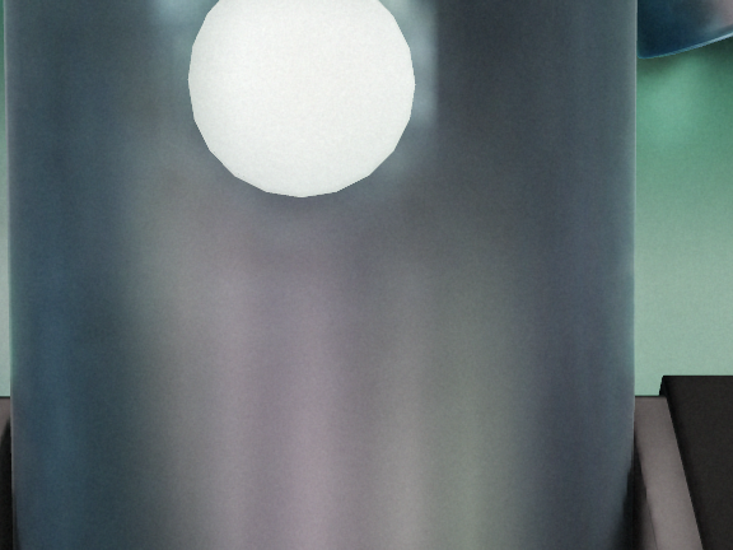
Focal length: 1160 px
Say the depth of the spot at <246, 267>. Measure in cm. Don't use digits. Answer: Seven centimetres
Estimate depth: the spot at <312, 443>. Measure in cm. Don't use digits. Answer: Seven centimetres
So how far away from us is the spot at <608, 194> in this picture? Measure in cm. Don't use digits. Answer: Eight centimetres
